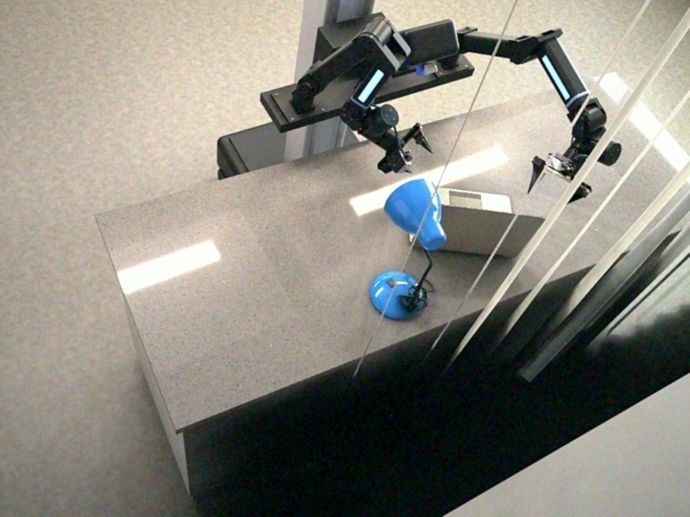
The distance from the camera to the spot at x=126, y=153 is 2.96 metres.
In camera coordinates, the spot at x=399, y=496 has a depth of 2.38 metres.
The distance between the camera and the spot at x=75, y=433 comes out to 2.32 metres.
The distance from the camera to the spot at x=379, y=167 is 1.99 metres.
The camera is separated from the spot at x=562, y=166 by 1.74 metres.
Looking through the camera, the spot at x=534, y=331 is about 2.44 metres away.
